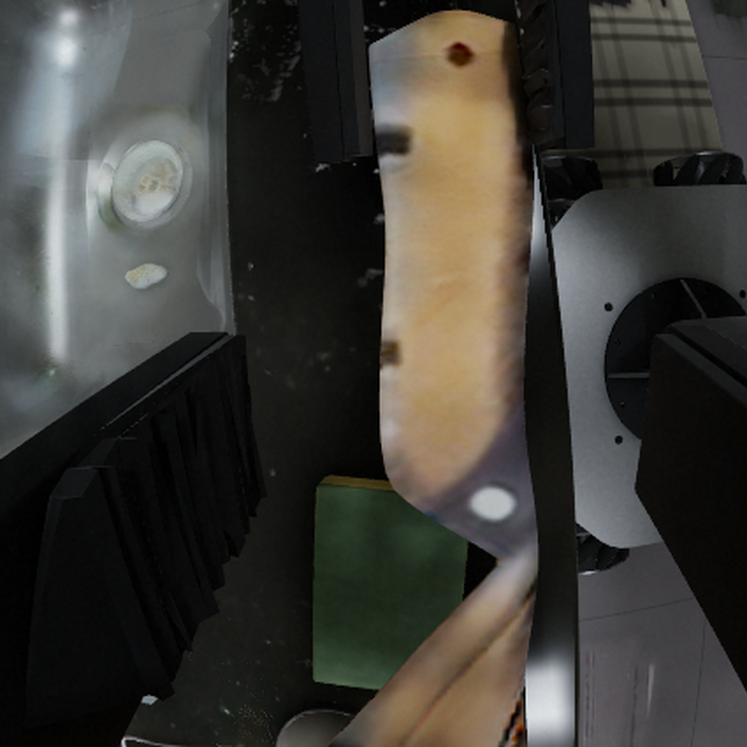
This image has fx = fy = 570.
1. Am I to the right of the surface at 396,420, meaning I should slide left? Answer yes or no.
yes
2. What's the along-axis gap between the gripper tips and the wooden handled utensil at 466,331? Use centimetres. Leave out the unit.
4.1
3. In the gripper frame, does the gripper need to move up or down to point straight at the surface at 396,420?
down
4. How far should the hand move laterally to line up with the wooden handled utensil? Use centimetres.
0.4 to the right
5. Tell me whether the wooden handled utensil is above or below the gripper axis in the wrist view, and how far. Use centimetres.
0.3 up
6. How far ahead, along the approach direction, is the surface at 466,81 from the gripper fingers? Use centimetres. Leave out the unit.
6.6
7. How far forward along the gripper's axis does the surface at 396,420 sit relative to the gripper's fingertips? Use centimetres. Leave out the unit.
3.2
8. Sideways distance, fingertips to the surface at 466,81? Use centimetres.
0.5 to the right
